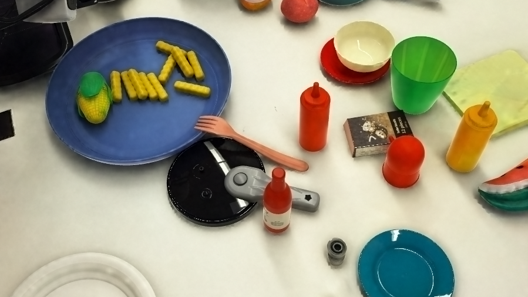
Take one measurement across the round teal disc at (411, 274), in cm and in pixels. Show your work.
True size ≈ 9.9 cm
Edges: (358, 274), (453, 274)
Size in the image = 453 − 358 = 95 px
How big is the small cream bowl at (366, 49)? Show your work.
True size ≈ 7.9 cm
Edges: (336, 34), (389, 57)
Size in the image = √((389 − 336)² + (57 − 34)²) = 58 px
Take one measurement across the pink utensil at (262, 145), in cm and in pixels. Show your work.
True size ≈ 14.6 cm
Edges: (199, 119), (308, 164)
Size in the image = √((308 − 199)² + (164 − 119)²) = 118 px
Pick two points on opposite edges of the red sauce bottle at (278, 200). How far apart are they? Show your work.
True size ≈ 3.1 cm
Edges: (263, 200), (291, 200)
Size in the image = 291 − 263 = 28 px
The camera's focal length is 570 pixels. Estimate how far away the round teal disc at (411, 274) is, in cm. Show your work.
Distance from the camera = focal length × true size ÷ size in the image = 570 × 9.9 ÷ 95 = 59.4 cm
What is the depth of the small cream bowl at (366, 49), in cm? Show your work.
Distance from the camera = focal length × true size ÷ size in the image = 570 × 7.9 ÷ 58 = 77.6 cm
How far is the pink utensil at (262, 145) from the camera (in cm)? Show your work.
Distance from the camera = focal length × true size ÷ size in the image = 570 × 14.6 ÷ 118 = 70.5 cm
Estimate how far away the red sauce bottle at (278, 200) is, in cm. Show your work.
Distance from the camera = focal length × true size ÷ size in the image = 570 × 3.1 ÷ 28 = 63.1 cm
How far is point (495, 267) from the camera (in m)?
0.61
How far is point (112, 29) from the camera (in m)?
0.83
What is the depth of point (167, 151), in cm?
72.0
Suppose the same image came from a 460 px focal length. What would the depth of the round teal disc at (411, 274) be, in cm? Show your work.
Distance from the camera = focal length × true size ÷ size in the image = 460 × 9.9 ÷ 95 = 47.9 cm
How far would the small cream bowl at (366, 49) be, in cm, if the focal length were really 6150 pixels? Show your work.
Distance from the camera = focal length × true size ÷ size in the image = 6150 × 7.9 ÷ 58 = 837.7 cm
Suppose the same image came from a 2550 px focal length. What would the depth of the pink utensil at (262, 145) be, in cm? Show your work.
Distance from the camera = focal length × true size ÷ size in the image = 2550 × 14.6 ÷ 118 = 315.5 cm
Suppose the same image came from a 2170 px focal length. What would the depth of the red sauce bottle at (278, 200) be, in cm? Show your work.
Distance from the camera = focal length × true size ÷ size in the image = 2170 × 3.1 ÷ 28 = 240.2 cm
